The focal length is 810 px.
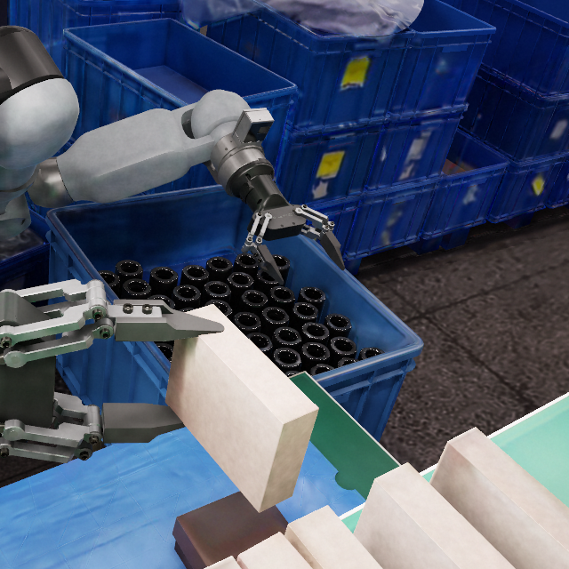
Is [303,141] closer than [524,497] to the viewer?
No

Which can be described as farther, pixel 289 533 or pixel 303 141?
pixel 303 141

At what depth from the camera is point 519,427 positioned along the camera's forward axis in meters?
0.553

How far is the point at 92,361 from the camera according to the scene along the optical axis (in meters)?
1.365

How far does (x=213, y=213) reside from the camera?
1.604 metres

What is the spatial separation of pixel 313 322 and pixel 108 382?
354 mm

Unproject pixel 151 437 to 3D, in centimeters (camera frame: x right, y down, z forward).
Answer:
(-7.7, 8.9, 47.0)

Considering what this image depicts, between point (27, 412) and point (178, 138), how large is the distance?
2.603 ft

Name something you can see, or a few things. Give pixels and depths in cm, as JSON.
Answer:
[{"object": "sanding sponge", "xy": [212, 404], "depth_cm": 44.3}]

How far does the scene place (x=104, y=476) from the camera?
931 mm

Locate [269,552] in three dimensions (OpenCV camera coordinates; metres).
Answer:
(-0.006, 0.114, 0.345)

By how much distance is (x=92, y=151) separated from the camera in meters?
1.172

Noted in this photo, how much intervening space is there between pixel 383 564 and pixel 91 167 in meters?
0.879

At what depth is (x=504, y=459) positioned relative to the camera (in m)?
0.423

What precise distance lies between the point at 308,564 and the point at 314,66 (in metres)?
1.990

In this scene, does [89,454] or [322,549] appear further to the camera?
[89,454]

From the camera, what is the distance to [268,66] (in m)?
2.333

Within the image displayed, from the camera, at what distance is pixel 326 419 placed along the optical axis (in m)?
1.087
